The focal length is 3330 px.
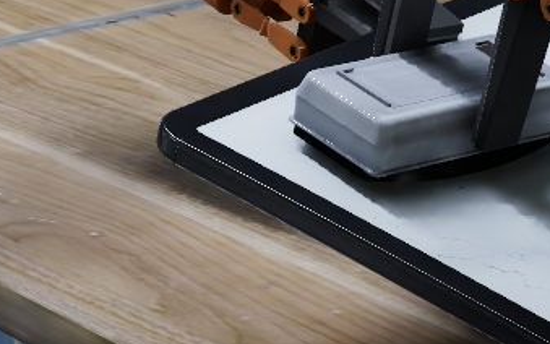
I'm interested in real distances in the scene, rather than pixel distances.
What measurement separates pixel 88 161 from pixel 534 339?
0.486 meters

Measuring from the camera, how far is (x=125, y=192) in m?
1.584

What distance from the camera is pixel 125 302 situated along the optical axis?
4.673ft

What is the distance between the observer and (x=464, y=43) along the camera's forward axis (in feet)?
4.379

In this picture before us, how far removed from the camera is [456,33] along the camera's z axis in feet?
4.603

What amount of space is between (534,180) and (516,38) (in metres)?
0.071

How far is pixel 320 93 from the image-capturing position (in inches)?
50.18

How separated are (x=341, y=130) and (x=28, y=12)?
713mm

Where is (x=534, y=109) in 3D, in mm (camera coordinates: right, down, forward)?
(102, -24, 1307)

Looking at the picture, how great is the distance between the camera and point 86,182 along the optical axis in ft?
5.263

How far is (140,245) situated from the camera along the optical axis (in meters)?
1.501

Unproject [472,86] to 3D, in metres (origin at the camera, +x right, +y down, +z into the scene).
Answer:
(0.077, -0.033, 1.298)

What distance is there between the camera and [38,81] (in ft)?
5.895

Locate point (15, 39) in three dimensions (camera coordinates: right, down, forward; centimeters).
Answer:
(-14.7, -7.5, 189.2)

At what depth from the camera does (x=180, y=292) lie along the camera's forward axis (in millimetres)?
1432

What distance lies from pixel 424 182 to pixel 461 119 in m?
0.029
